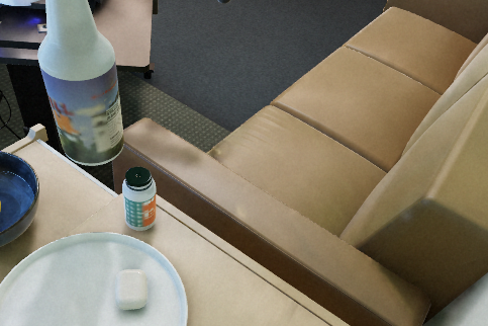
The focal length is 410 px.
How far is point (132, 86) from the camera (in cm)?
215.7
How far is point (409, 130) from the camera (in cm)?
144.0
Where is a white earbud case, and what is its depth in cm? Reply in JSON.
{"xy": [129, 297], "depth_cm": 56.9}
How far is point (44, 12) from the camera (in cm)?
104.1
